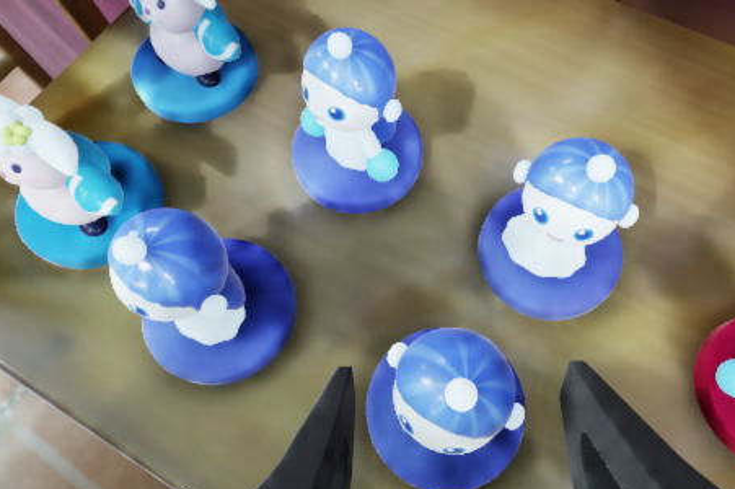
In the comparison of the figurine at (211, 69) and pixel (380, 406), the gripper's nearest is pixel (380, 406).
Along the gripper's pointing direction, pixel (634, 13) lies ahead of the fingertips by 143 mm.
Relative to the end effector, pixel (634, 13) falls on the right.
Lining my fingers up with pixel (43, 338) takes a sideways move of 124 mm to the left.
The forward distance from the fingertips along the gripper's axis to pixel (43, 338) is 30 mm.
